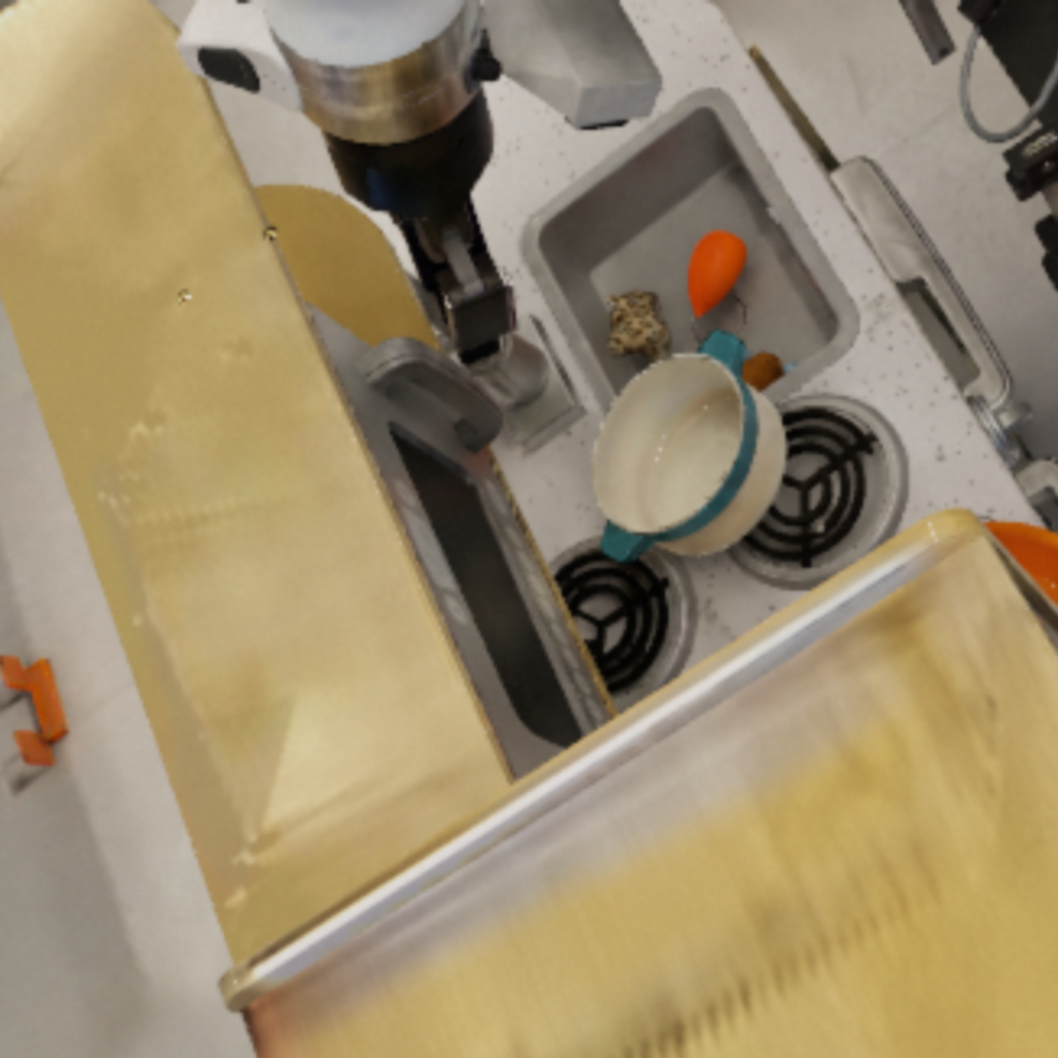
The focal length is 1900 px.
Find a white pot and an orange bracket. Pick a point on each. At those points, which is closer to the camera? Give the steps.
White pot: pixel (679, 446), depth ≈ 130.1 cm
Orange bracket: pixel (47, 702), depth ≈ 232.6 cm
Comparison: 130.1 < 232.6
Closer: white pot
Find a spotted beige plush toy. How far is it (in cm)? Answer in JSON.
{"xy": [634, 335], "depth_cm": 138.2}
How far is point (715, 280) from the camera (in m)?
1.372
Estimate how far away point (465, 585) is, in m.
0.950
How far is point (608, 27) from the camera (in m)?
0.806
